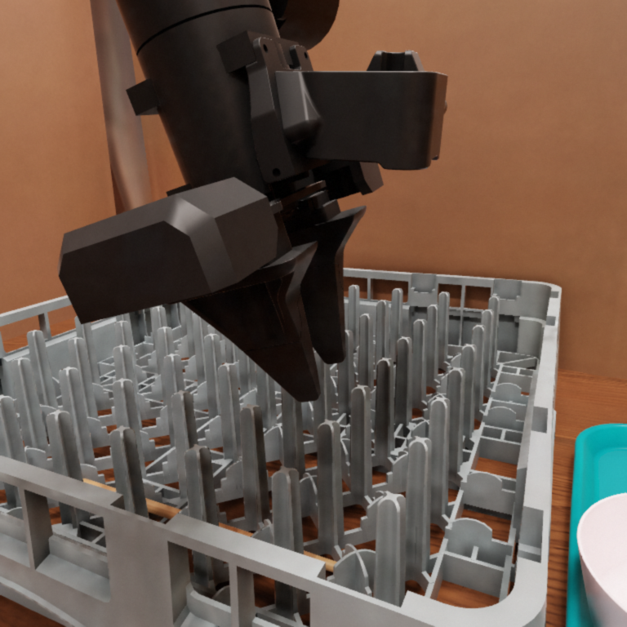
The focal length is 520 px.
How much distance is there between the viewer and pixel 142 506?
0.306 m

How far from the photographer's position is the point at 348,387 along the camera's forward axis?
18.00 inches

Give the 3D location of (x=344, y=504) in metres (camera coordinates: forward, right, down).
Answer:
(0.356, 0.021, 0.131)

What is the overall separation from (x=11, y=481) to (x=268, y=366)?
13.3 centimetres

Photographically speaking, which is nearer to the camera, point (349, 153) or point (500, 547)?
point (349, 153)

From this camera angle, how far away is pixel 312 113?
0.180 metres

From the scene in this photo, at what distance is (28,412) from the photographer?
40.6 cm

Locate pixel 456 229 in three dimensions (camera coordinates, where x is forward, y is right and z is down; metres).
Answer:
(0.610, 0.169, -0.100)

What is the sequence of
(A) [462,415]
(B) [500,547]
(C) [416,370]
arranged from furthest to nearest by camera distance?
(C) [416,370] > (A) [462,415] > (B) [500,547]

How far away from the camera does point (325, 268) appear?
0.827 feet

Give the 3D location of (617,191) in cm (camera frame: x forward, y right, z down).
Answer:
(52.1, 30.6, -12.3)

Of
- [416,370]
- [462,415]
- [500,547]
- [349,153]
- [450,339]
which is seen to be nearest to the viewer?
[349,153]

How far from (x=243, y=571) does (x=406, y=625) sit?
0.209 ft

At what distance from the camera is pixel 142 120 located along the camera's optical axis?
0.814 meters

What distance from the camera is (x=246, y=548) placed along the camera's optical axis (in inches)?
7.47

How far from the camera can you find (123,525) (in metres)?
0.212

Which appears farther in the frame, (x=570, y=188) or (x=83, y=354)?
(x=570, y=188)

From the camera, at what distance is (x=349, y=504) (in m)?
0.358

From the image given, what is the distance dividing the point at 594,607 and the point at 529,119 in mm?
466

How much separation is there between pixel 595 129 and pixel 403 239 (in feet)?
0.755

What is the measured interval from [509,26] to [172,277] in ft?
1.768

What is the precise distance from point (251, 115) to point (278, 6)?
8.4 centimetres

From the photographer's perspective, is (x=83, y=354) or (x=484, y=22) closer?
(x=83, y=354)
